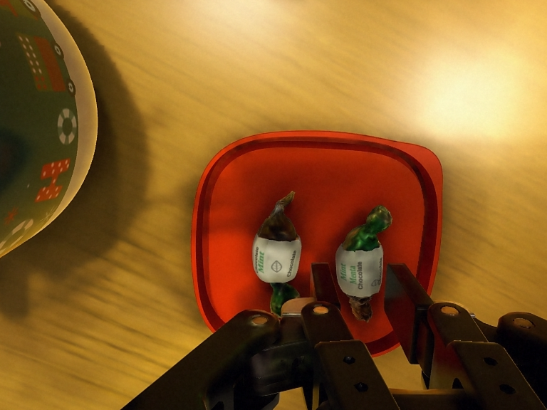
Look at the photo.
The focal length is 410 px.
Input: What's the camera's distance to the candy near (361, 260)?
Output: 174 mm.
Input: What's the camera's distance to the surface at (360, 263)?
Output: 174 mm.
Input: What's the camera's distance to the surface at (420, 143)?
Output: 187 mm.
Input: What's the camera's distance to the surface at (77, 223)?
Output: 202 mm.
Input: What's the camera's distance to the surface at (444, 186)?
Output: 192 mm.
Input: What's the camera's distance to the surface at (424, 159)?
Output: 175 mm.
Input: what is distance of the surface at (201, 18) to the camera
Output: 175 mm.
